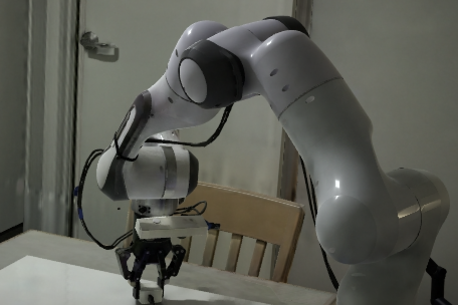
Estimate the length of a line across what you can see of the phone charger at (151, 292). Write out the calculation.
Actual size ≈ 4.5 cm
Endpoints: (139, 292), (162, 292)
Apparent size = 162 - 139 = 23 px
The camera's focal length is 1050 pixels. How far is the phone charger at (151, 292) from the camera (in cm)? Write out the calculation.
Distance = focal length × actual size / apparent size = 1050 × 4.5 / 23 = 205.4 cm
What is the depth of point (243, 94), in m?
1.560
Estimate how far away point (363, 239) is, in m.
1.349
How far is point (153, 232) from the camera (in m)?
1.935
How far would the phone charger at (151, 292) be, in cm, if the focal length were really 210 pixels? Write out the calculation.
Distance = focal length × actual size / apparent size = 210 × 4.5 / 23 = 41.1 cm
